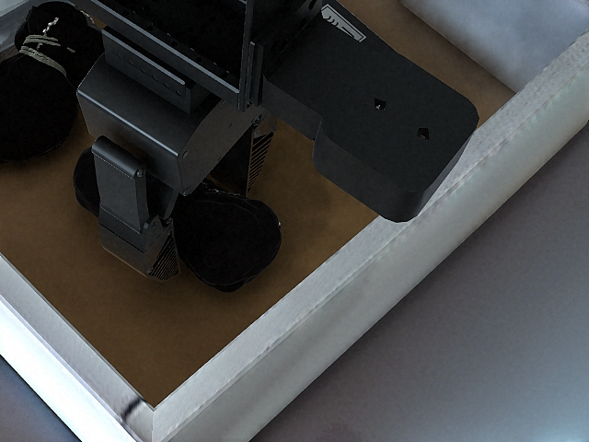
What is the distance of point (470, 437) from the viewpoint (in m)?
0.593

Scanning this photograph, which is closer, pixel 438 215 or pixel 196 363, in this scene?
pixel 438 215

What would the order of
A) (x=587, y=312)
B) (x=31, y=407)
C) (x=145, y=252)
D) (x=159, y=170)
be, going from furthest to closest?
(x=587, y=312) > (x=31, y=407) > (x=145, y=252) > (x=159, y=170)

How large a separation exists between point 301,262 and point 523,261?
12.2cm

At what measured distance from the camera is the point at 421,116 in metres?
0.435

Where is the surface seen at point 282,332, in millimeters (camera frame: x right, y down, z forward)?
(-5, 47, 499)

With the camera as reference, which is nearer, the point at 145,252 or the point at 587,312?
the point at 145,252

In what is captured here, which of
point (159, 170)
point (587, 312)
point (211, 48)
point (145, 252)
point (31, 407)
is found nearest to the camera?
point (211, 48)

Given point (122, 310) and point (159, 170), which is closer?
point (159, 170)

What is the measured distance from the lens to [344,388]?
603 millimetres

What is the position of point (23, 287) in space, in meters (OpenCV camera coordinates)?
(-0.116, 0.029, 0.504)

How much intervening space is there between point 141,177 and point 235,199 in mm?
111

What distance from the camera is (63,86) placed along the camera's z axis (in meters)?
0.637

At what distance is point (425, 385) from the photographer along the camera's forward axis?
60.6 cm

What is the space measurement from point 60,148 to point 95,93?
182mm

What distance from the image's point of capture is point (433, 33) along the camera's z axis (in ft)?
2.334

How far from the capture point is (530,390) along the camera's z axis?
60.7 cm

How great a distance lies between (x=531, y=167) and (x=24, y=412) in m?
0.299

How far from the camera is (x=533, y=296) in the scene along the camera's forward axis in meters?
0.634

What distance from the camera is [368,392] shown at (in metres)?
0.602

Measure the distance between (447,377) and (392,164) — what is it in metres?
0.215

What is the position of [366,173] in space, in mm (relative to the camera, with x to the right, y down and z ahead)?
(26, -17, 428)

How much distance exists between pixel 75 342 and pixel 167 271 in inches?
4.01
